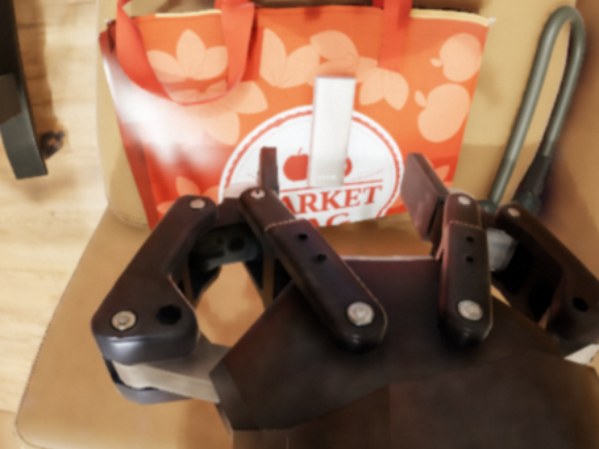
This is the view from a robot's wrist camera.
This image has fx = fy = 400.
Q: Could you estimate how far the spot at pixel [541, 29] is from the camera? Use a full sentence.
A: In this image, the depth of the spot at pixel [541, 29] is roughly 31.5 centimeters.
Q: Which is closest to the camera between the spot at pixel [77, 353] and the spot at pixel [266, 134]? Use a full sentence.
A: Of the spot at pixel [77, 353] and the spot at pixel [266, 134], the lower depth value goes to the spot at pixel [77, 353].
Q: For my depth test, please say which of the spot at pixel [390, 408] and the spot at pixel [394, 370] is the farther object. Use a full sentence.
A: Ranking the spot at pixel [390, 408] and the spot at pixel [394, 370] by depth, the farther comes out as the spot at pixel [394, 370].
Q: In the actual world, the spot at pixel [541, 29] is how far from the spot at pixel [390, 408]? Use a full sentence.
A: From the spot at pixel [541, 29] to the spot at pixel [390, 408] it is 42.0 centimeters.
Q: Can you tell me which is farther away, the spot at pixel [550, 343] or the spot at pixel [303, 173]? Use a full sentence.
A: Comparing the spot at pixel [303, 173] and the spot at pixel [550, 343], the more distant object is the spot at pixel [303, 173].
